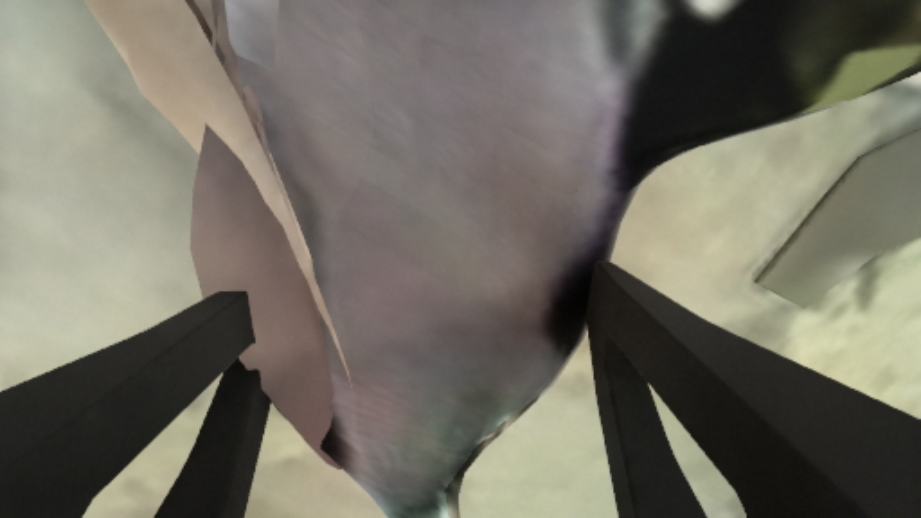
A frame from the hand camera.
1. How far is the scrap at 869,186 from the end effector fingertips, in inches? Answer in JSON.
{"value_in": 5.4}
